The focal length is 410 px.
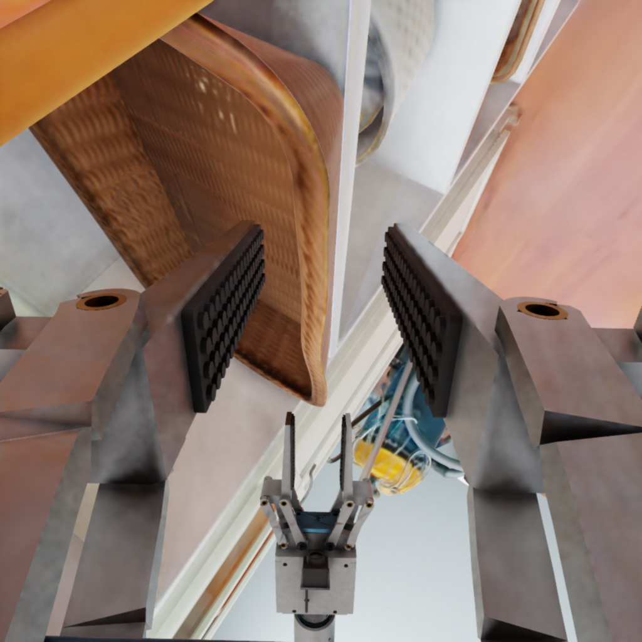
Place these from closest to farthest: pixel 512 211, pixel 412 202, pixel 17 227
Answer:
pixel 17 227 < pixel 412 202 < pixel 512 211

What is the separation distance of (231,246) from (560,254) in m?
1.440

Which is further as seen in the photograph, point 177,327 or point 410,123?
point 410,123

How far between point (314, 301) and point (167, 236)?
0.258 meters

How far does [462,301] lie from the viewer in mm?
68

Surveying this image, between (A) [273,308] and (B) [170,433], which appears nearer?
(B) [170,433]

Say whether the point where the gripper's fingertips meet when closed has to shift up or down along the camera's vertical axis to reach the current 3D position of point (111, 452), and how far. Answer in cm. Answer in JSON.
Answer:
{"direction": "down", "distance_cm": 4.0}

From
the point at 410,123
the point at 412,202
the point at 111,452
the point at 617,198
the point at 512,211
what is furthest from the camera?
the point at 512,211

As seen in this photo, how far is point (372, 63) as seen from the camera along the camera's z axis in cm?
35.9

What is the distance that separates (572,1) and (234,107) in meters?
0.944

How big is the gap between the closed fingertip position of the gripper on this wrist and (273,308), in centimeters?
29.8

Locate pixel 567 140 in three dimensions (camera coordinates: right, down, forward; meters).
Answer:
(0.619, -0.455, 1.022)

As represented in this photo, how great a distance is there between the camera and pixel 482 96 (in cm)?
44.8

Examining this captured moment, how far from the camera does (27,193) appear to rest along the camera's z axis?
15.49 inches

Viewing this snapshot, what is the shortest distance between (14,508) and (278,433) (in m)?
0.421

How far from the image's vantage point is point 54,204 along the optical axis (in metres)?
0.423

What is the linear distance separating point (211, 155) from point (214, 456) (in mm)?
292

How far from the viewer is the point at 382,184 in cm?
58.7

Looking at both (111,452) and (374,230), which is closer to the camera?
(111,452)

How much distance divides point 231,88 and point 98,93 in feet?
0.406

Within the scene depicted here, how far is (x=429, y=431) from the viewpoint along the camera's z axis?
1976mm

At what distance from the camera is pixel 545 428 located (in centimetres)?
3.3

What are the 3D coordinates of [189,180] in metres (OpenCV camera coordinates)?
(-0.101, -0.109, 0.314)

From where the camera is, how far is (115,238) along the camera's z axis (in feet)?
1.212

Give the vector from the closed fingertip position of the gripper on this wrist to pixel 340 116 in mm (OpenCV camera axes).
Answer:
(7, -65, 39)

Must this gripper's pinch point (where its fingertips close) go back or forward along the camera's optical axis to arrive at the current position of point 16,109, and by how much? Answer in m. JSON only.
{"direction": "back", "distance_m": 0.059}

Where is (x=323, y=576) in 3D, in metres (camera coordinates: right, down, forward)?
(0.003, 0.234, 0.372)
